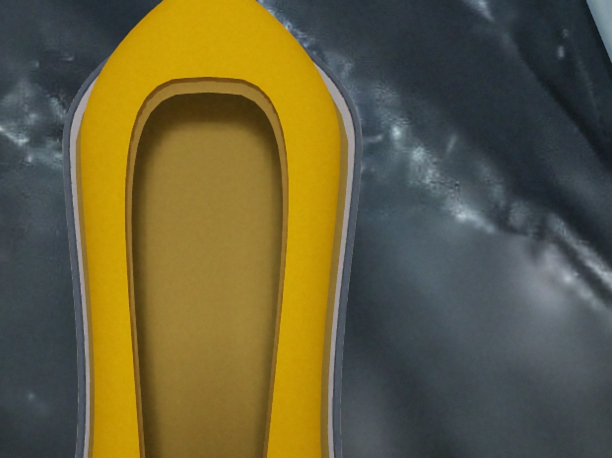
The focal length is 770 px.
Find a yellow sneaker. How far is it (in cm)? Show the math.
Position in the image: (170, 229)
Edge pixels: (72, 283), (348, 285)
Apparent size = sqrt((348 - 72)**2 + (285 - 283)**2) = 276 px
Actual size ~ 6.1 cm
Depth = focal length * actual size / apparent size = 770 * 6.1 / 276 = 17.0 cm
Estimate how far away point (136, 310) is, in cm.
16.8
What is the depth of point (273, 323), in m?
0.167
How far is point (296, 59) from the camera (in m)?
0.158
